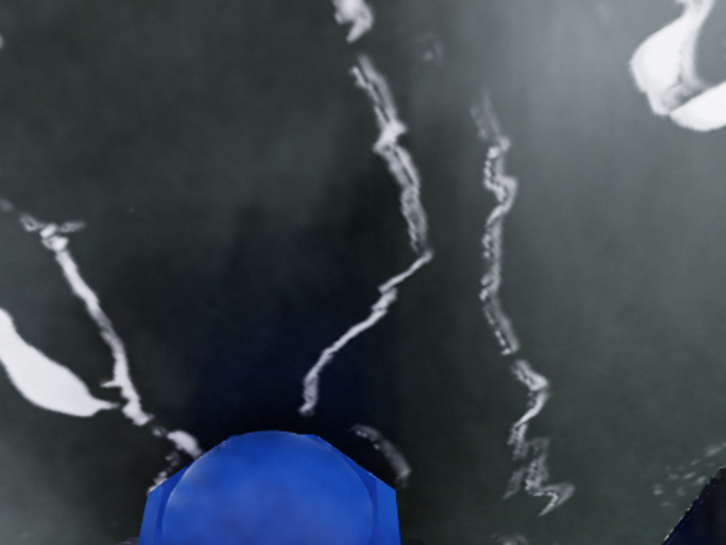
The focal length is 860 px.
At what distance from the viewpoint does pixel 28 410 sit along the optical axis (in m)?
0.133

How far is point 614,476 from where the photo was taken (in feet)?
0.473

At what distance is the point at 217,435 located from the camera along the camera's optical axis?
13.6 cm

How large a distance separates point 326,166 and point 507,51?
27 mm

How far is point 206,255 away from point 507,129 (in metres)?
0.045

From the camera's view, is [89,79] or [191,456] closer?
[89,79]

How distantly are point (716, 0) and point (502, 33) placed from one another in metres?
0.026

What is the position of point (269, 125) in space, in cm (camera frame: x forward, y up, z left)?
(11.1, 1.9, 1.2)

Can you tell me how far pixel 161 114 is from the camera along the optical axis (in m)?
0.110

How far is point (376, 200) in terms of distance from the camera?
11.7 centimetres

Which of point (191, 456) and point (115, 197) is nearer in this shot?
point (115, 197)

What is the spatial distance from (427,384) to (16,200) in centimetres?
6.6

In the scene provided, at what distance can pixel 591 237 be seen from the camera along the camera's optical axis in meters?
0.121

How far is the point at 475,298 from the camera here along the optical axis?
12.6 cm

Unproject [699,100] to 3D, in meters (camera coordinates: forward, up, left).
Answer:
(0.112, 0.022, -0.043)

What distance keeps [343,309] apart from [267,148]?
0.089 ft

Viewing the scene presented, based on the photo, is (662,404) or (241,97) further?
(662,404)

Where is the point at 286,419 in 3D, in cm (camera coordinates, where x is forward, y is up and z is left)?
(13.5, -2.3, 1.2)

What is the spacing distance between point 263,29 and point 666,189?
58 millimetres

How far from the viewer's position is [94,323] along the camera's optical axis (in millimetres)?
125

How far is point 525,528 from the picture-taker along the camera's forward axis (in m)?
0.149
